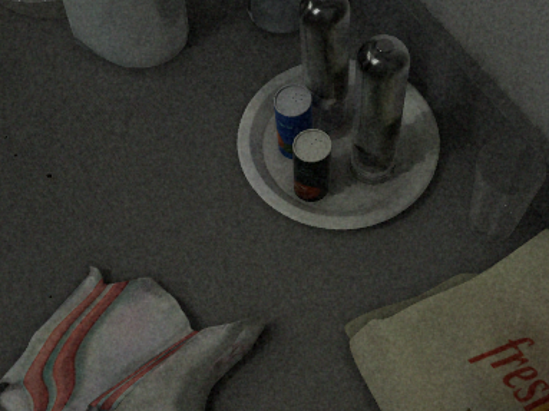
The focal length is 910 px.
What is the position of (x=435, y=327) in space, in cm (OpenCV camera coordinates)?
(16.4, 12.5, 92.1)

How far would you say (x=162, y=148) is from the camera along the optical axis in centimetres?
105.7

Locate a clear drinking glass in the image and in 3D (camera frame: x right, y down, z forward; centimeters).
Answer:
(498, 195), at (22.0, -1.0, 88.0)

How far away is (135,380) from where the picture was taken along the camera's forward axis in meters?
0.876

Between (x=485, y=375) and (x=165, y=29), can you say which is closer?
(x=485, y=375)

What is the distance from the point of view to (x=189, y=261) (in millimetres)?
987

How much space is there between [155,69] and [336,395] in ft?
1.504

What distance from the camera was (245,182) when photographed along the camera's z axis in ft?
3.382

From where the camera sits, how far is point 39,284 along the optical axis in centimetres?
98.2

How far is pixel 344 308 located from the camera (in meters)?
0.954

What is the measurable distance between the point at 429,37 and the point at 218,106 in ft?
0.854

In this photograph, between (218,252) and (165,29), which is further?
(165,29)

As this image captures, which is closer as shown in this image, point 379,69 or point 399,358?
point 379,69

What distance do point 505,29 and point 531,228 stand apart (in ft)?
0.738

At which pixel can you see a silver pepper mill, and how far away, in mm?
(367, 159), 973 mm

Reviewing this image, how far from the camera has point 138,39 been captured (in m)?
1.063

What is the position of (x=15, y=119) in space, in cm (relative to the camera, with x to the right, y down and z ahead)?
(-30.4, -10.1, 108.4)

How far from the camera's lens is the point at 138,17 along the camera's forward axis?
1029 millimetres

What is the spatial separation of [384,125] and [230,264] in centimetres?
22.7

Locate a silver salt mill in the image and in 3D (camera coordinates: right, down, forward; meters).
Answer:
(324,86), at (0.053, -0.126, 0.958)
